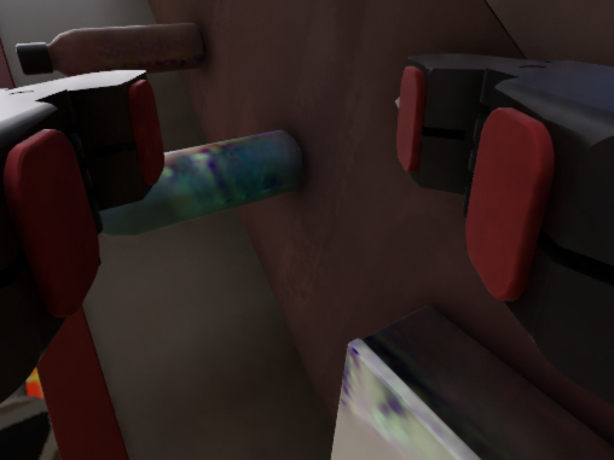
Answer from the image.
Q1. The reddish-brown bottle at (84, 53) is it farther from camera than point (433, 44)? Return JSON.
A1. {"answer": true}

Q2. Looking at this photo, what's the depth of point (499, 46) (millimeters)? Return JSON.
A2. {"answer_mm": 155}

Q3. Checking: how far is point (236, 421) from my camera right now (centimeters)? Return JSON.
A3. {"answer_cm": 34.2}

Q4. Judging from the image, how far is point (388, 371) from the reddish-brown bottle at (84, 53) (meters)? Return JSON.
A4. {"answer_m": 0.319}

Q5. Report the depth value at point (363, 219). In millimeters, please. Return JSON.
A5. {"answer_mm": 250}

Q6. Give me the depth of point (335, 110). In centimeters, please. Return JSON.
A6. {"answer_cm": 24.2}

